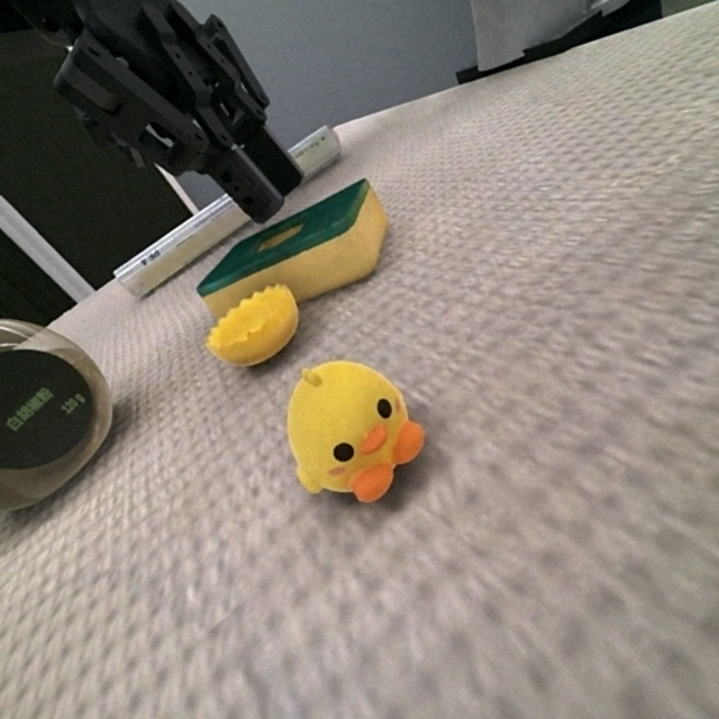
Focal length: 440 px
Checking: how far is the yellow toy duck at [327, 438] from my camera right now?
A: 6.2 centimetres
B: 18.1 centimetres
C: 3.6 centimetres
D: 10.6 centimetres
D
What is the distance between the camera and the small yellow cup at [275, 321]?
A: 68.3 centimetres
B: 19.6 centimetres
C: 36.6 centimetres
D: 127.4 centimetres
B
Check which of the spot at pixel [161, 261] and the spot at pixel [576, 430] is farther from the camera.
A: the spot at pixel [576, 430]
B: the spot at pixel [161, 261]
B
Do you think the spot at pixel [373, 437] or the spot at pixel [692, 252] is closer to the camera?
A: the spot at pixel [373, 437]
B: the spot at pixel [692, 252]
A
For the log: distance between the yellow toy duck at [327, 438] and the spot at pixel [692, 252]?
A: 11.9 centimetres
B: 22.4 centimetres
A
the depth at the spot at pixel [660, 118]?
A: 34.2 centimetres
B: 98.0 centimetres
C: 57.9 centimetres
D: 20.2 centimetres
D
